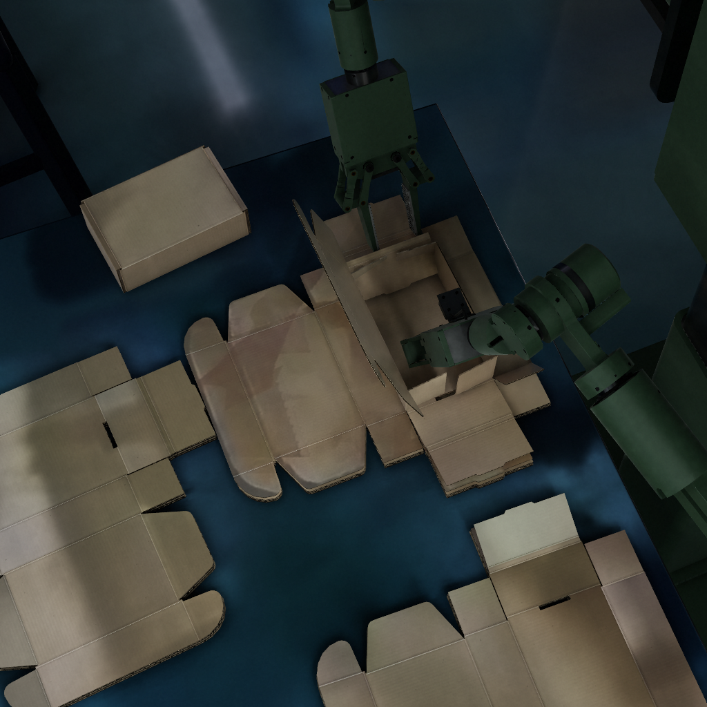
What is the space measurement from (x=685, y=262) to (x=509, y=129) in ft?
1.458

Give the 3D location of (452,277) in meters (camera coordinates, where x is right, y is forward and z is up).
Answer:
(0.119, 1.672, 0.091)

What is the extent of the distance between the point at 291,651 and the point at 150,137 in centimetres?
150.8

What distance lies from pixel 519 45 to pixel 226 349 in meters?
1.427

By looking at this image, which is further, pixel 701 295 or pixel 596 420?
pixel 596 420

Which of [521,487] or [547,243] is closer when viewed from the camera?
[521,487]

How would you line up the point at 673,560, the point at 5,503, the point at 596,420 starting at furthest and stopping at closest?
the point at 596,420
the point at 673,560
the point at 5,503

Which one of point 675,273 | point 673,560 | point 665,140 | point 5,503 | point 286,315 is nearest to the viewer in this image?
point 665,140

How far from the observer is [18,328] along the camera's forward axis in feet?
5.655

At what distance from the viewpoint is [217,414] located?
1.646m

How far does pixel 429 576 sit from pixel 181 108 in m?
1.522

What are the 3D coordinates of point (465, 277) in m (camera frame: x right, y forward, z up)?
(0.139, 1.725, 0.094)

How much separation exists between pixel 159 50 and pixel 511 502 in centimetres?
162.4

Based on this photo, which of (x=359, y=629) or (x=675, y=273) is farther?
(x=675, y=273)

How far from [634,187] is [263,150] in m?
0.730

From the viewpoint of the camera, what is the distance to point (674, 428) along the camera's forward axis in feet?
4.249

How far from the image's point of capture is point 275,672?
4.969ft

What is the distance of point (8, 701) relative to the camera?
1492 mm

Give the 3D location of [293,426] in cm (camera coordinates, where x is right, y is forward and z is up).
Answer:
(-7.1, 163.7, -8.6)

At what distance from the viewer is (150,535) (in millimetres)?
1576

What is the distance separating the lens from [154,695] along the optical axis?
150.6 centimetres

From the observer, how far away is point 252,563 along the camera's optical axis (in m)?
1.573

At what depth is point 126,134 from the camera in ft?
9.146
